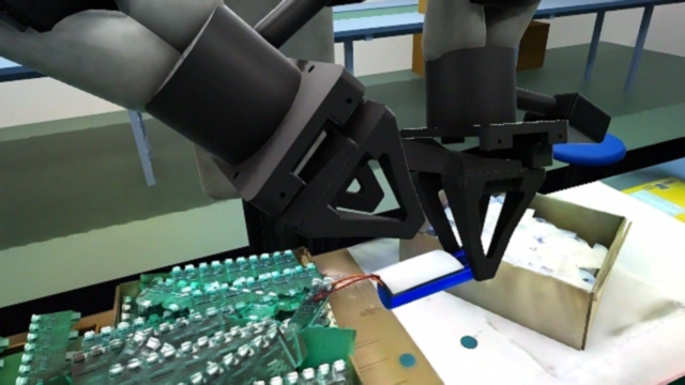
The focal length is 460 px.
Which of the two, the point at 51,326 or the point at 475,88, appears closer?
the point at 475,88

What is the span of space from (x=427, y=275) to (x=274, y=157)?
0.473 feet

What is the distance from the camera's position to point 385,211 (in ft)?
7.151

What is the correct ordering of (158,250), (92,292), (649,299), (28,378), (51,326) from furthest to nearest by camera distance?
(158,250) → (92,292) → (649,299) → (51,326) → (28,378)

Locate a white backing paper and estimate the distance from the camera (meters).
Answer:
(408, 274), 0.283 meters

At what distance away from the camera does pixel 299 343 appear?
0.392m

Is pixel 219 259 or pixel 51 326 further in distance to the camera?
pixel 219 259

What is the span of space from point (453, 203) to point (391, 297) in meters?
0.069

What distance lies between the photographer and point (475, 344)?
19.22 inches

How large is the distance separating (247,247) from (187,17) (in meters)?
1.842

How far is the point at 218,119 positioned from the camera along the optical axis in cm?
18.6

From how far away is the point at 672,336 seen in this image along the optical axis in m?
0.489

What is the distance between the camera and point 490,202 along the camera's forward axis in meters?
0.637

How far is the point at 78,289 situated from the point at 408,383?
170.0 cm

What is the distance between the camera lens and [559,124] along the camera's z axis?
0.264 metres

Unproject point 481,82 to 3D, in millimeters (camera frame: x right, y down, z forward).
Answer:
(81, -64, 270)

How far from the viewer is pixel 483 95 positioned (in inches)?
10.66

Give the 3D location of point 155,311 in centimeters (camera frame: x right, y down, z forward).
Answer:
(-18.7, 12.0, 46.1)
